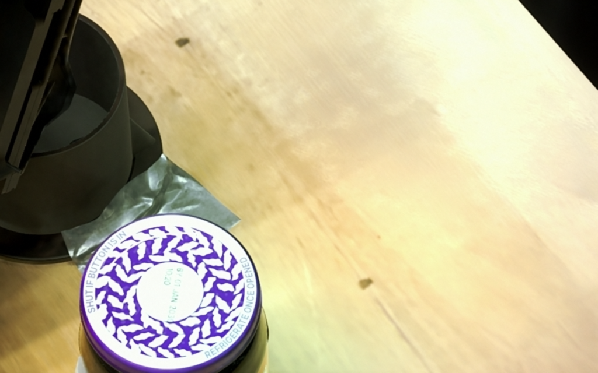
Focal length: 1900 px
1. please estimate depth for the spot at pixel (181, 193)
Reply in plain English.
The spot at pixel (181, 193) sits about 85.7 centimeters away.
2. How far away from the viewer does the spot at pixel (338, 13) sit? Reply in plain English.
Around 90.9 centimeters.
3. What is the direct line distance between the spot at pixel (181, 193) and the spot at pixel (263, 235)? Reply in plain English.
I get 4.3 centimeters.
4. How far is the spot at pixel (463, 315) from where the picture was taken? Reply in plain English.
That's 82.8 centimeters.
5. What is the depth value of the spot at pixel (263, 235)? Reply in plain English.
I'd estimate 84.7 centimeters.
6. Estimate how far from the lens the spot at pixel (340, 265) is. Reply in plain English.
84.0 centimeters.
